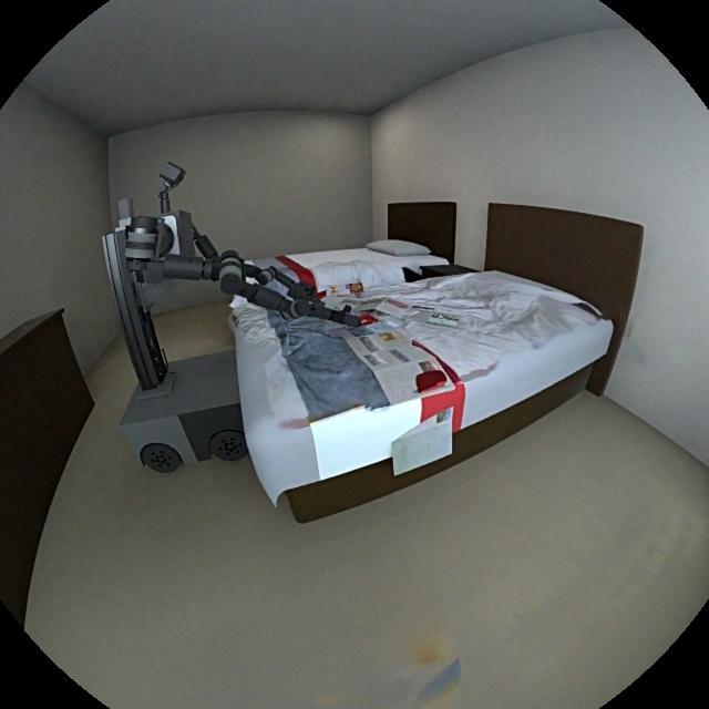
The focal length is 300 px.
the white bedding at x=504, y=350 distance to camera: 100 centimetres
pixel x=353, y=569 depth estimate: 79 centimetres
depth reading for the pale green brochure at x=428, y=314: 132 centimetres
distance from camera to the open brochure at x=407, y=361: 92 centimetres
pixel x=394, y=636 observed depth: 57 centimetres
